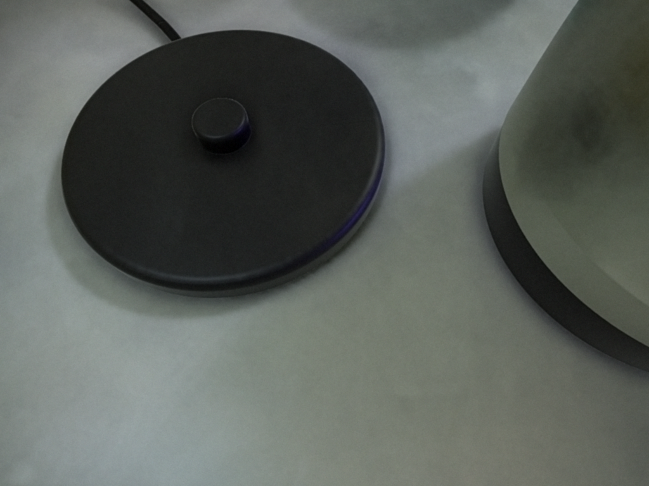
Determine whether pixel x=286, y=133 or the black power cord at x=163, y=22 is closer to the camera.
Answer:
pixel x=286, y=133
Give the depth of pixel x=266, y=85 relative to the camera.
Answer:
19.7 cm
Which one is closer to the lens, pixel x=257, y=19 or pixel x=584, y=11, in this image?
Answer:
pixel x=584, y=11
I want to know how far pixel x=96, y=240 is from the camera.
Answer:
15.9 cm
What's the depth of pixel x=76, y=104 in this frame?
Answer:
21.5 cm
Taking depth into account, what's the distance between pixel x=584, y=11 and the black power cord at x=163, y=22?
Answer:
22.8 cm
